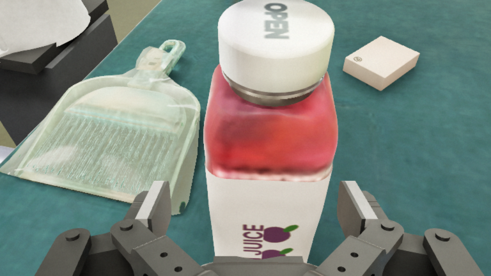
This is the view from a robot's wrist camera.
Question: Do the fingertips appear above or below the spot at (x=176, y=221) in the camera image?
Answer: Above.

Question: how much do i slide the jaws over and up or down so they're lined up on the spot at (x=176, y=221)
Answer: Left by 0.060 m / down by 0.073 m.

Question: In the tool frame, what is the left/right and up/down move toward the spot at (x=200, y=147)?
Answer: Left by 0.047 m / down by 0.038 m.

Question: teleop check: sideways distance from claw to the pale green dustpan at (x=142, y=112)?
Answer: Left by 0.099 m.

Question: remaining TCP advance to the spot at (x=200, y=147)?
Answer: About 0.158 m.

